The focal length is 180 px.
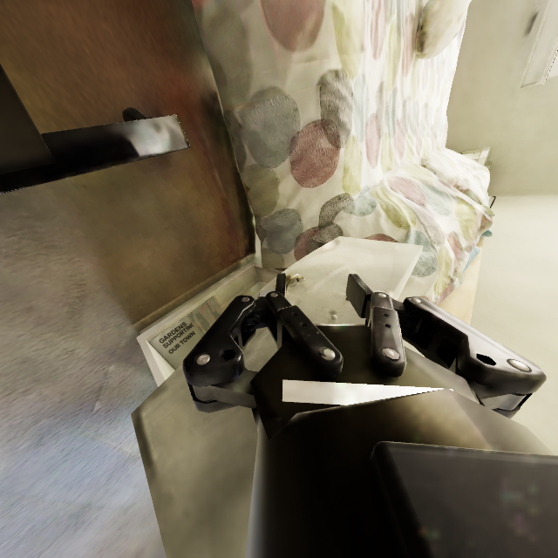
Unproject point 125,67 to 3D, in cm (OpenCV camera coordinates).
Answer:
(-37.4, -51.7, 44.4)

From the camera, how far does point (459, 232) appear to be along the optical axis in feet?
2.16

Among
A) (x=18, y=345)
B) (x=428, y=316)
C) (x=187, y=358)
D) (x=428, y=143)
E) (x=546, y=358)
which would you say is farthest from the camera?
(x=428, y=143)

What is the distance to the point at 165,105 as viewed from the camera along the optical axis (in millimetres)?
512

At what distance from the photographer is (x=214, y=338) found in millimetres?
85

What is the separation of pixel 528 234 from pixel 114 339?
218.9 cm

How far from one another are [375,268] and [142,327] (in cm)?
70.2

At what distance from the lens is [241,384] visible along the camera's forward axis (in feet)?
0.24

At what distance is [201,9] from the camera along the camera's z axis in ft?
1.12

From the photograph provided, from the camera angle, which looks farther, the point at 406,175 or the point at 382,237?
the point at 406,175

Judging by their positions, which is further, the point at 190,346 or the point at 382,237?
the point at 190,346

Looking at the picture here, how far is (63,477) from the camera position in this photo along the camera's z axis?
543 mm

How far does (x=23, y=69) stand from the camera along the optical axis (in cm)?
35.3

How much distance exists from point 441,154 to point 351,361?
1.51 metres

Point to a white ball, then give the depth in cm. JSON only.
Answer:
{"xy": [445, 17], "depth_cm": 54.8}

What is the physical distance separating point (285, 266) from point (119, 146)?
487 millimetres

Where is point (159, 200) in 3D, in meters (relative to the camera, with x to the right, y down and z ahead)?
(-0.363, -0.240, 0.554)

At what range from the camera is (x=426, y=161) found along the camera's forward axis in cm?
92.3
